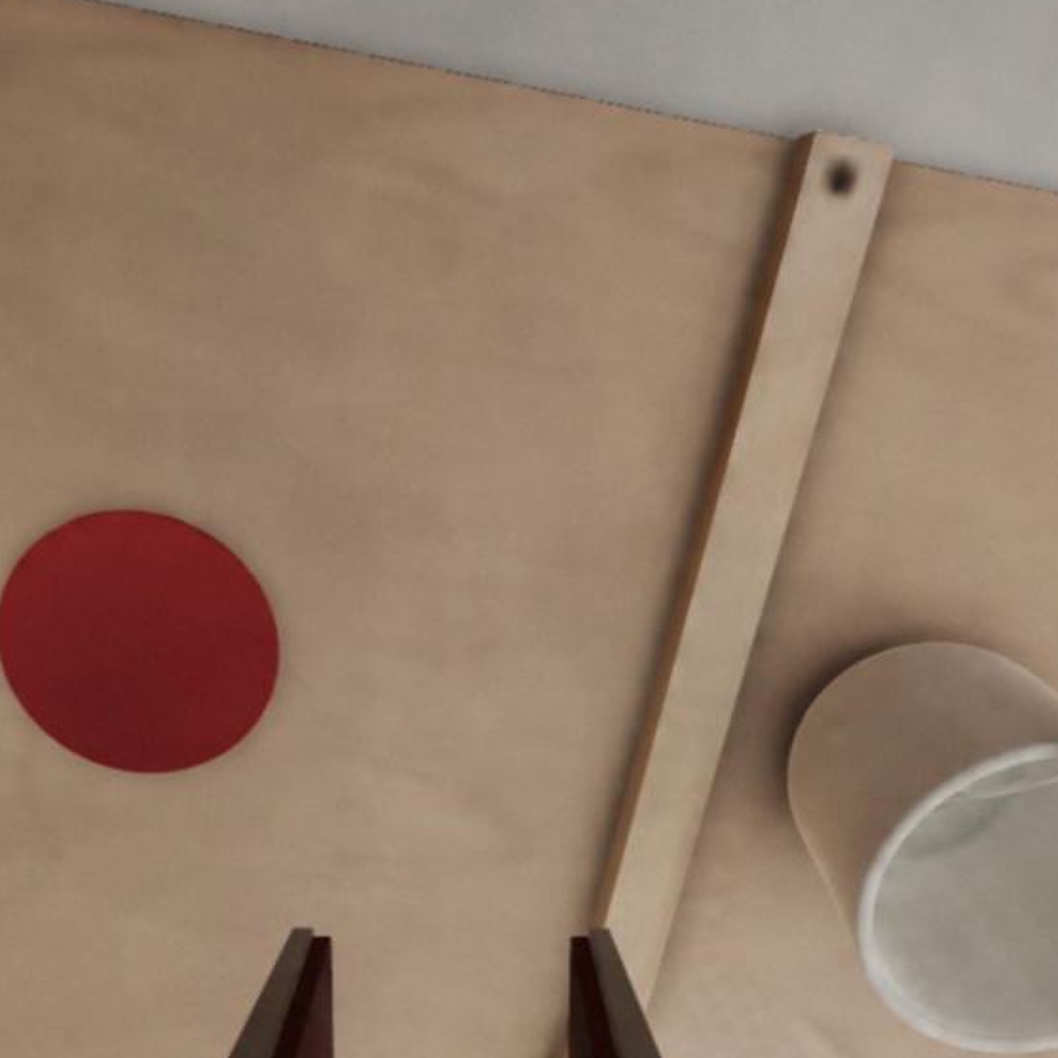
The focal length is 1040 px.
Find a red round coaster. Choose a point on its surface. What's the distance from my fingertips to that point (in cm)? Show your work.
Where the fingertips would meet: at (450, 1001), depth ≈ 16.9 cm
Red round coaster: at (135, 629), depth ≈ 32.6 cm
Ahead = object depth − fingertip depth = 32.6 − 16.9 = 15.7 cm
Right of the fingertips ≈ -10.2 cm
Down from the fingertips ≈ -5.4 cm
Total distance = √(ahead² + right² + down²) = √(15.7² + (-10.2)² + (-5.4)²) = 19.5 cm
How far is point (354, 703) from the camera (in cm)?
33.6
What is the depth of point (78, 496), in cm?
31.5
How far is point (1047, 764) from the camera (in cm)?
32.1
